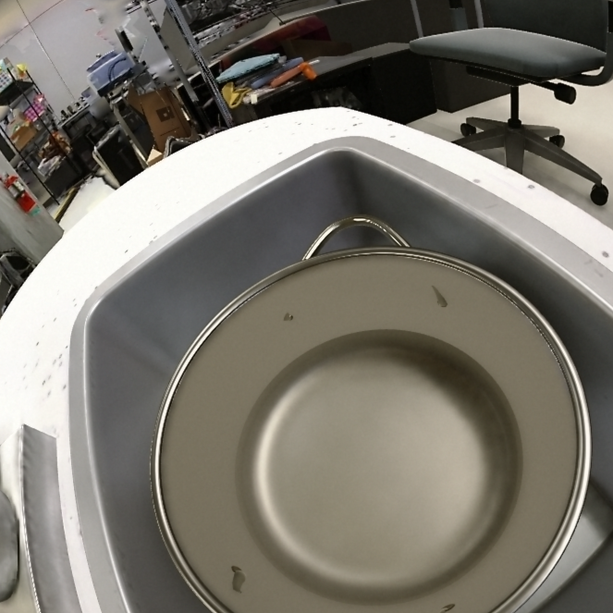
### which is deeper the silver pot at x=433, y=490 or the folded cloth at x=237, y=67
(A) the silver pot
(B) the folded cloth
B

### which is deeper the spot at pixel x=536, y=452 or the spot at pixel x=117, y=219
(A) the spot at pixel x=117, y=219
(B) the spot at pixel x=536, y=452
A

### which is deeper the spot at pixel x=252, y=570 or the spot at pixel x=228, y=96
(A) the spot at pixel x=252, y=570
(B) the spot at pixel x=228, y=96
B

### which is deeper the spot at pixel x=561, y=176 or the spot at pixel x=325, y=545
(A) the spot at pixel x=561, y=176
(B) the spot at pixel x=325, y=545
A

